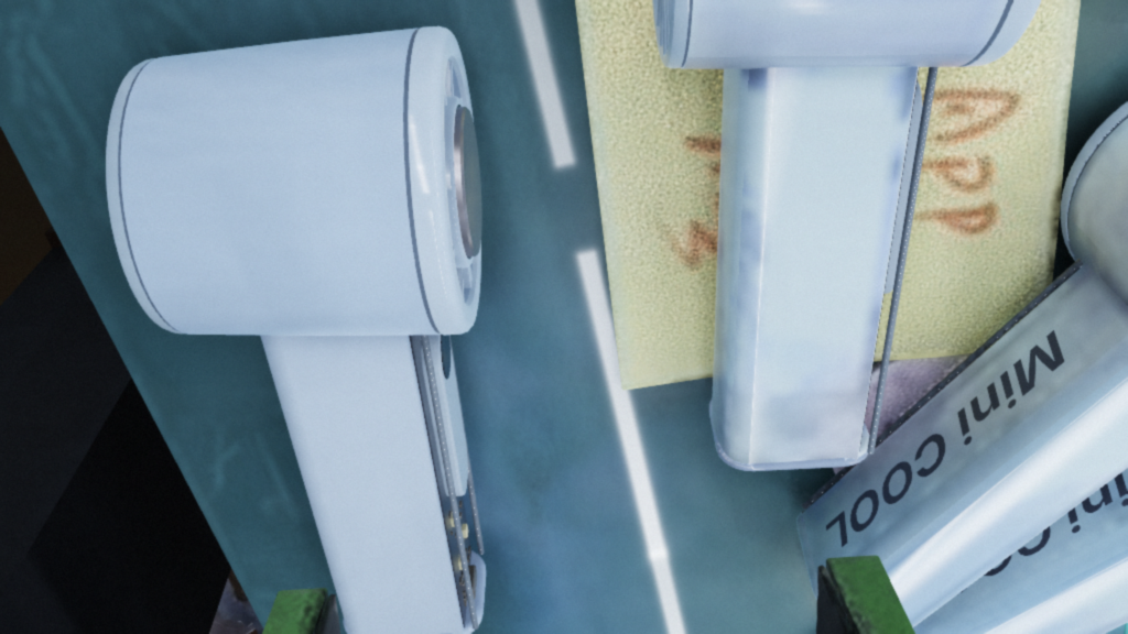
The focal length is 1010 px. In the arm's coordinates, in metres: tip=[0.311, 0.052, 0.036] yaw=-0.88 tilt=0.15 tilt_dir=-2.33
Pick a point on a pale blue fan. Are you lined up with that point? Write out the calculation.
Pale blue fan: at (806, 341)
Where the gripper would land: (552, 283)
Error right in the picture ≈ 0.053 m
Error up in the picture ≈ -0.001 m
Picture right, in the arm's axes = (cos(yaw), sin(yaw)) = (cos(-0.88), sin(-0.88)) = (0.637, -0.771)
Picture up, in the arm's axes = (-sin(yaw), cos(yaw)) = (0.771, 0.637)
Move = error right × picture right + error up × picture up = 0.053 × (0.637, -0.771) + (-0.001) × (0.771, 0.637) = (0.033, -0.041) m
Target = tip + move = (0.311, 0.052) + (0.033, -0.041) = (0.344, 0.011) m
Distance to move = √(0.033² + (-0.041)²) = 0.053 m
Lined up (within 0.02 m)? 0.053 ≥ 0.02, so no
